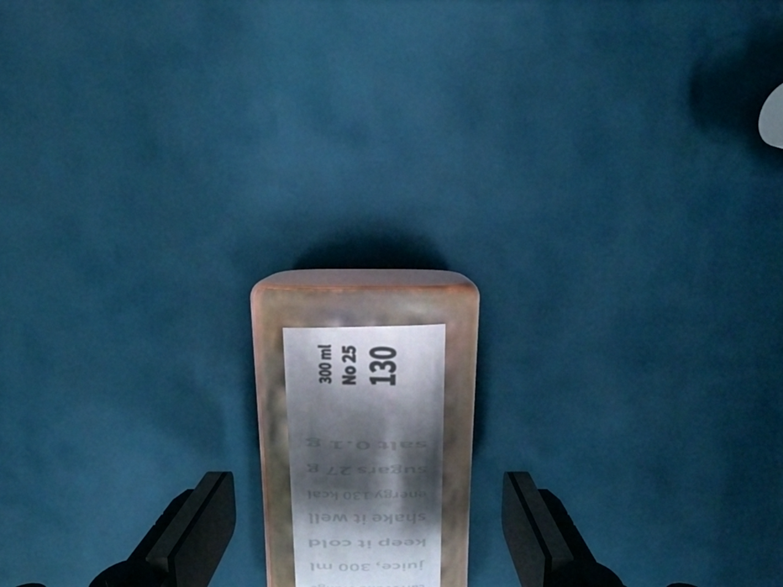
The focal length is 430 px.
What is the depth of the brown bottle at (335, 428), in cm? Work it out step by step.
Physical size ≈ 5.9 cm
Edge pixels: (258, 428), (472, 428)
Size in pixels = 472 - 258 = 214 px
Depth = focal length · physical size / size in pixels = 430 · 5.9 / 214 = 11.9 cm
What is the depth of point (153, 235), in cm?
14.5
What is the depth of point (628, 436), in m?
0.159
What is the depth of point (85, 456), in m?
0.160
